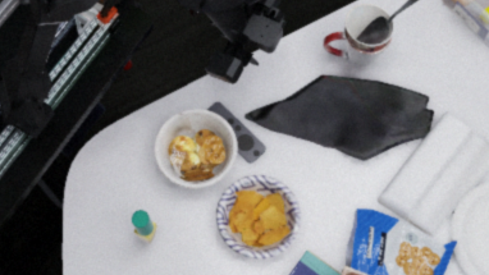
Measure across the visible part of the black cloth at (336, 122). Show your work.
Real span ≈ 14.9 cm
Endpoints: (329, 148), (351, 78)
Apparent span = √((351 - 329)² + (148 - 78)²) = 73 px
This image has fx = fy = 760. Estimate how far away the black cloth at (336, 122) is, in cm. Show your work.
Depth = focal length × real span / apparent span = 760 × 14.9 / 73 = 155.1 cm
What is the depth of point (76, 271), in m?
1.37
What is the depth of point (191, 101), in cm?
151.1
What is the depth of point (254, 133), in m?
1.47
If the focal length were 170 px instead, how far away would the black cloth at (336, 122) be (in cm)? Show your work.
Depth = focal length × real span / apparent span = 170 × 14.9 / 73 = 34.7 cm
